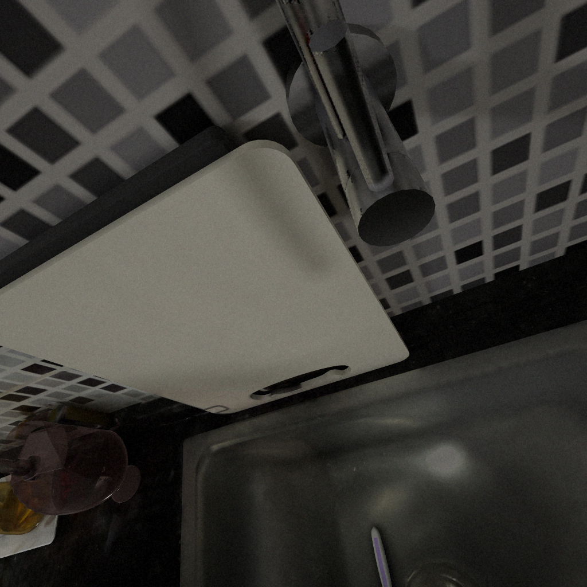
1. Camera distance of the beige cutting board at (259, 316)? Give it in mm. Format: JSON
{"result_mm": 293}
2. How far is the tap fitting at (375, 194) from where the picture was taken? Give it in mm. Format: JSON
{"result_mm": 115}
3. whats closer to the camera the grey cutting board at (177, 160) or the spot at pixel (488, 353)
Format: JSON
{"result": "grey cutting board at (177, 160)"}
4. please estimate depth for the pink soap dispenser at (73, 473)
Give it in mm. Format: JSON
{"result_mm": 430}
5. Has the spot at pixel (117, 266) got more than 90 millimetres of space between it and the camera? Format: JSON
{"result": true}
6. Distance, the spot at pixel (222, 258) to the tap fitting at (375, 194)? Give it in mm. Format: JSON
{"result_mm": 136}
7. Looking at this photo, is the spot at pixel (222, 258) or the spot at pixel (446, 454) farther from where the picture was taken? Format: JSON
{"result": "spot at pixel (446, 454)"}
8. Determine whether the spot at pixel (367, 186) is positioned at a distance of less than 60 millimetres from the camera. Format: JSON
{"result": false}
